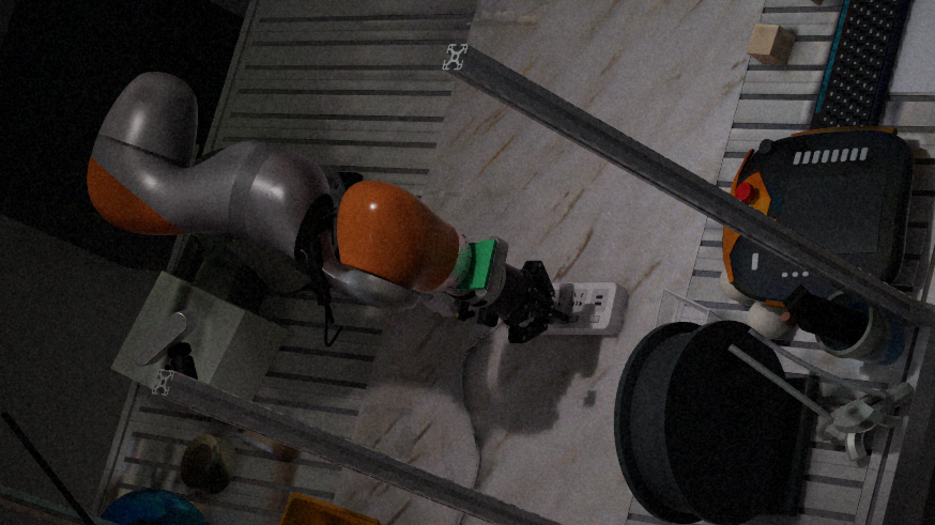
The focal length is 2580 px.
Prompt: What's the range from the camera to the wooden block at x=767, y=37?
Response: Around 3.69 meters

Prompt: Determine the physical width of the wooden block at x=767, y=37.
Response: Around 0.06 meters

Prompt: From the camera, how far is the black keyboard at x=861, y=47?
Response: Around 3.59 meters

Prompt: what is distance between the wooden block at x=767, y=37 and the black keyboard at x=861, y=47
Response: Around 0.16 meters

